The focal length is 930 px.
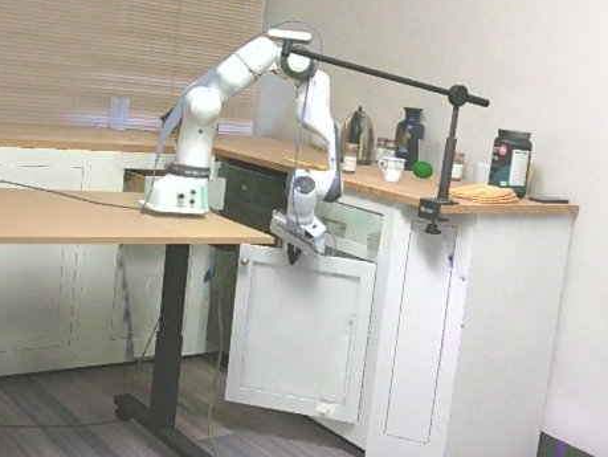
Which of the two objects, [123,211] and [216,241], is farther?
[123,211]

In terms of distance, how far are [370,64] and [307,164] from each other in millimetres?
806

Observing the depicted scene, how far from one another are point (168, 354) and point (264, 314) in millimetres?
372

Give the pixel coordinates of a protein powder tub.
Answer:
(502, 167)

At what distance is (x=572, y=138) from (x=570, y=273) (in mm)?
474

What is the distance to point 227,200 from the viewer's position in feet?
12.508

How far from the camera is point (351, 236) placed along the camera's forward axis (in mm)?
3196

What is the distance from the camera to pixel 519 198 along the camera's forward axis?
3174mm

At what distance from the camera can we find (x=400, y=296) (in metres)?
3.039

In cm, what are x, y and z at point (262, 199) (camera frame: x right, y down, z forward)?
(-15.9, -11.3, 358.5)

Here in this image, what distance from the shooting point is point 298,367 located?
3205mm

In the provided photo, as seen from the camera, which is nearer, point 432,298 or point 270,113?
point 432,298

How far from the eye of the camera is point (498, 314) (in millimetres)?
3088

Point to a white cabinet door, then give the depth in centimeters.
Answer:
(314, 326), 317.3 centimeters

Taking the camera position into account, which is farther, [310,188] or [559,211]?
[559,211]

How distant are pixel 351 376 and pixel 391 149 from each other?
1.118 metres

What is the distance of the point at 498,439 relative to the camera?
3219mm

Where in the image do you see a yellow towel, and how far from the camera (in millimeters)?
(509, 198), 3028 millimeters

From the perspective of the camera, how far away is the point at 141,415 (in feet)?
10.368

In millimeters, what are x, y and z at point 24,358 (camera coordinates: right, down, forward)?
(-1059, 491, 3540)
